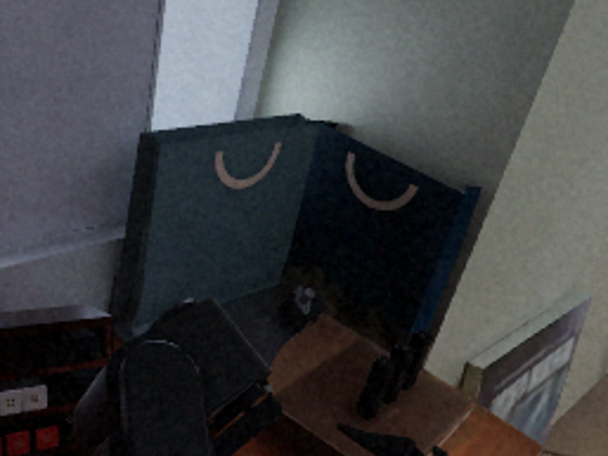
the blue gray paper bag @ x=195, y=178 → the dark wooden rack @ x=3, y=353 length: 322 millimetres
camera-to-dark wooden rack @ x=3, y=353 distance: 670 millimetres
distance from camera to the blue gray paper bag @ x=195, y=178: 888 millimetres
